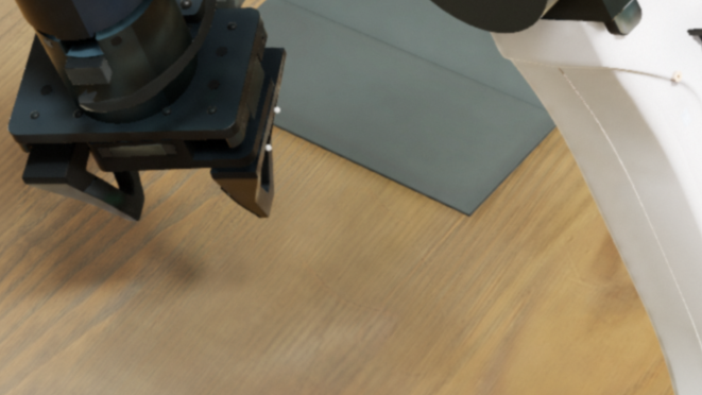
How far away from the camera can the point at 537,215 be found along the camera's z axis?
1053 mm

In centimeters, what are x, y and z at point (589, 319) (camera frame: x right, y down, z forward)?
(11.1, 5.6, 100.1)

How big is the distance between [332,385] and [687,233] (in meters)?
0.367

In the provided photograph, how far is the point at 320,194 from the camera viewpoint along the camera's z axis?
1090mm

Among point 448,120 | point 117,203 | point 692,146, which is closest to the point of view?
point 692,146

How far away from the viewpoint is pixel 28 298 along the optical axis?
107.6 cm

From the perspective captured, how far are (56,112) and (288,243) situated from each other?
200mm

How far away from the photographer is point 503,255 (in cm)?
103.9

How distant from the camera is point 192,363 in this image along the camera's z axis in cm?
102.6

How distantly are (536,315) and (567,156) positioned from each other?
0.105 meters

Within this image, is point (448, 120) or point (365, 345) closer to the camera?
point (365, 345)

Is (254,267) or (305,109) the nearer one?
(254,267)

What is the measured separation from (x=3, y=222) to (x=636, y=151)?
0.541 m

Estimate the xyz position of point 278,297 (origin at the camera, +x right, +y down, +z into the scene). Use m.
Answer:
(-0.035, 0.049, 1.046)

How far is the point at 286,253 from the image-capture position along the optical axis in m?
1.066

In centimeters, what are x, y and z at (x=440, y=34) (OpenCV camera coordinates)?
(4.7, -8.7, 114.4)

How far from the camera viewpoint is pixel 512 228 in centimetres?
105.0

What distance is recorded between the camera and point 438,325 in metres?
1.015

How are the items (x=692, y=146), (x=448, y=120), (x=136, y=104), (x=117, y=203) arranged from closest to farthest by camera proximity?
(x=692, y=146) < (x=136, y=104) < (x=117, y=203) < (x=448, y=120)

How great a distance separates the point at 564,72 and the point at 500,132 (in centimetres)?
46.1

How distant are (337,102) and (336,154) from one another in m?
0.037

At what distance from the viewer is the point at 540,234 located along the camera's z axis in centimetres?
104.4
